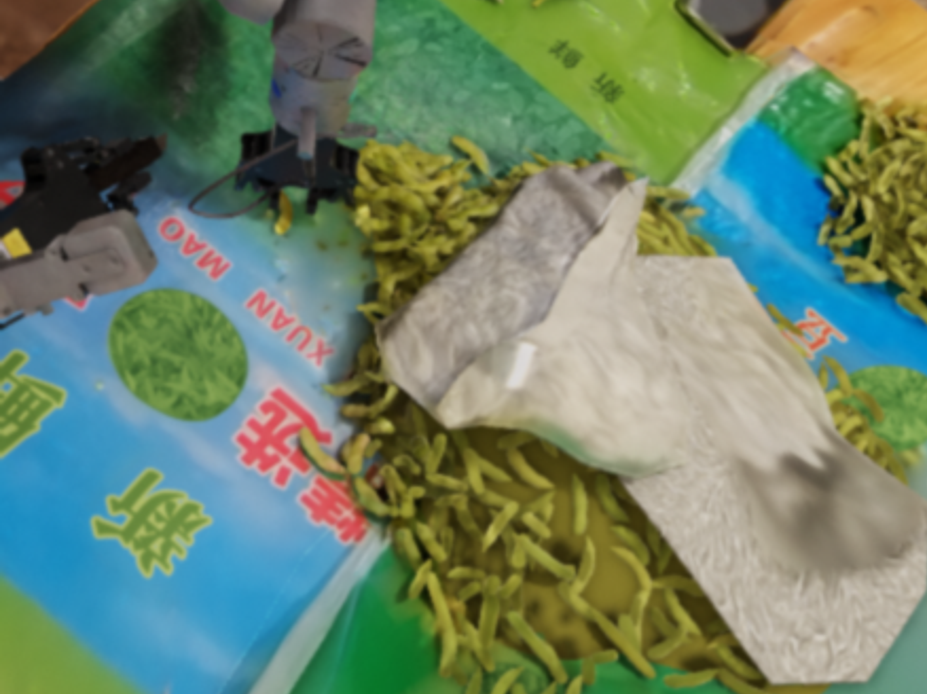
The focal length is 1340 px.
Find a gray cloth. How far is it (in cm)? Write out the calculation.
Pixel: (765, 542)
Edge pixels: (478, 235), (886, 653)
Size in the image = sqrt((886 - 478)^2 + (653 - 235)^2) = 584 px
True size ≈ 48.2 cm
Depth = focal length * true size / size in the image = 1340 * 48.2 / 584 = 110.6 cm
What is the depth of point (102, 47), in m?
1.102
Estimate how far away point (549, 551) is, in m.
1.038
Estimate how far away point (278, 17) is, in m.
0.806
